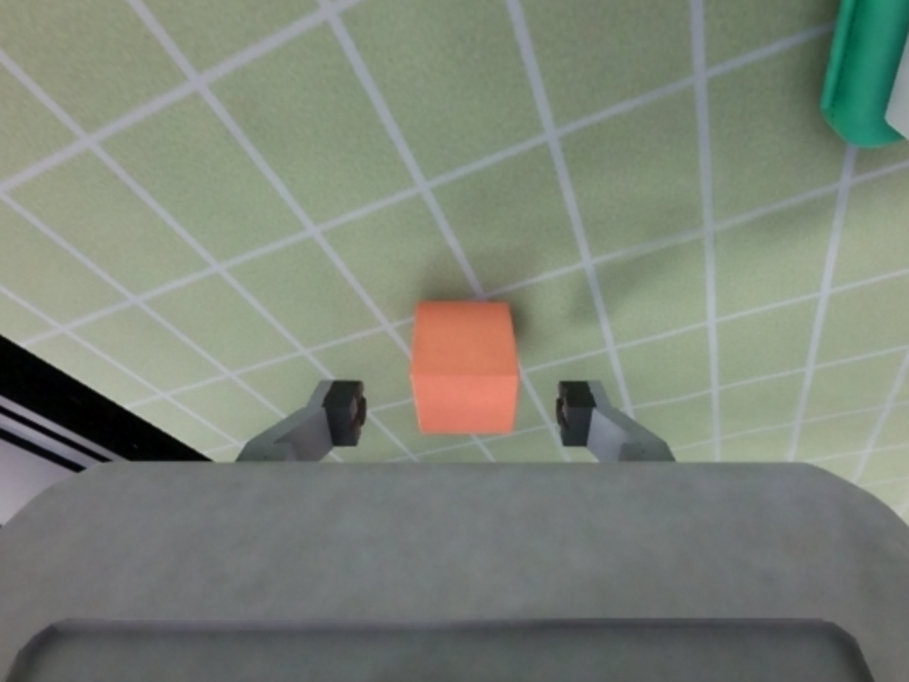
Can you confirm the spot at (873, 403) lies to the right of the end effector? (Y/N)
Y
To point the jaws dead-on at the spot at (738, 237), how much should they move horizontally and vertically in the end effector's frame? Use cm. Number only. Positive means right and down.
(9.2, -5.7)
What's the forward offset of the spot at (169, 424) from the fingertips along the tool axis? Use cm. Number only.
3.5
What advance is still needed to bring the fingertips level with the spot at (873, 403)? Use cm. Number only.
3.4
The spot at (169, 424) — how much sideways and how much up or down to line up? Use cm. Number only. Count right and down as positive.
(-14.8, 4.8)
